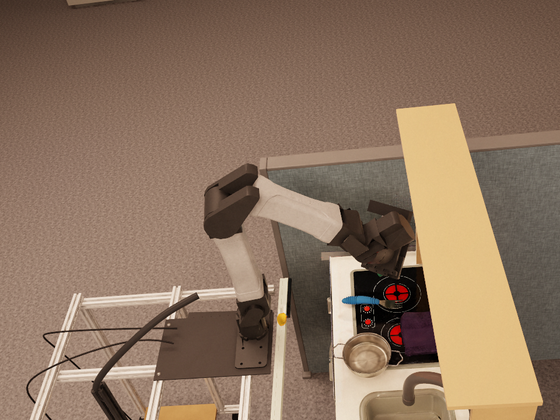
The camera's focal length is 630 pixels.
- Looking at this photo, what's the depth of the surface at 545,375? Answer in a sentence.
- I'd say 1.93 metres.
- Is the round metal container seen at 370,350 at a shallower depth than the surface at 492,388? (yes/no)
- No.
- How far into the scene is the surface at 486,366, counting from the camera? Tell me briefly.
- About 0.80 metres from the camera.
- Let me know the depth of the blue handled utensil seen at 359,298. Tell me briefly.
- About 1.43 metres.
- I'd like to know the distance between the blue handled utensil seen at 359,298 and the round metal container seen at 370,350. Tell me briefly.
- About 0.13 metres, straight-line.
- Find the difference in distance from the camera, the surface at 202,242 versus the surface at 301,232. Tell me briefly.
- 0.97 metres, approximately.
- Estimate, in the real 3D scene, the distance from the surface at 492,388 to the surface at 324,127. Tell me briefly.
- roughly 2.35 metres
